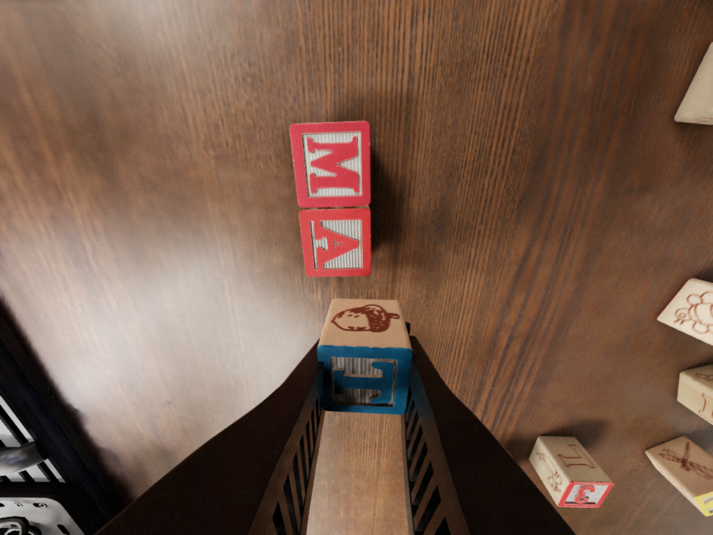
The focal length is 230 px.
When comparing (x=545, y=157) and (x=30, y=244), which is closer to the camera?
(x=545, y=157)

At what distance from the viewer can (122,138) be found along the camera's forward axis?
11.2cm

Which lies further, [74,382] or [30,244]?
[74,382]

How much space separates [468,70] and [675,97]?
3.76 inches

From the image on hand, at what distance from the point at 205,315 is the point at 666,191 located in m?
0.268

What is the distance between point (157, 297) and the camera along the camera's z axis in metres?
0.144

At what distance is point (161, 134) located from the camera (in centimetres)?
11.2

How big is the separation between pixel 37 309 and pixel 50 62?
0.480 feet

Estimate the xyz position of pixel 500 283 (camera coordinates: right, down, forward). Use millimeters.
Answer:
(87, 10, 136)

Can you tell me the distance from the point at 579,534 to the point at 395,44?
17.45 inches

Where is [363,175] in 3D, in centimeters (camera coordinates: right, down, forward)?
(0.3, -3.6, 8.8)

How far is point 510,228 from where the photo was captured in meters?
0.125

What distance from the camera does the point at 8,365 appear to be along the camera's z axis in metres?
0.157

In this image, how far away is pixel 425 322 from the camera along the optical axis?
0.481ft

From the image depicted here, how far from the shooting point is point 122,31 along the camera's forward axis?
98 millimetres

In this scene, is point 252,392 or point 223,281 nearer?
point 223,281

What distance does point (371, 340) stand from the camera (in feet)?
0.240
